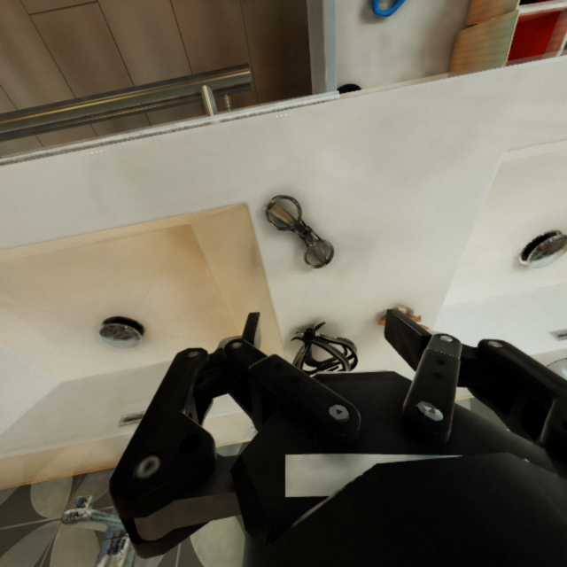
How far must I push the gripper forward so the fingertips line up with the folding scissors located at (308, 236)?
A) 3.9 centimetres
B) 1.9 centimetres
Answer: A)
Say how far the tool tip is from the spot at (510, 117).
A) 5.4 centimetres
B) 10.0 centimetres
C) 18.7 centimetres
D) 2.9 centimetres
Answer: C)
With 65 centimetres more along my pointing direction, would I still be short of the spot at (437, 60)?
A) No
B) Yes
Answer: A)
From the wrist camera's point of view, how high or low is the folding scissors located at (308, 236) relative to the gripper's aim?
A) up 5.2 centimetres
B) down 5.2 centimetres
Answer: A)
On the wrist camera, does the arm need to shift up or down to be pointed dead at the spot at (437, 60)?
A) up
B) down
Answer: A)
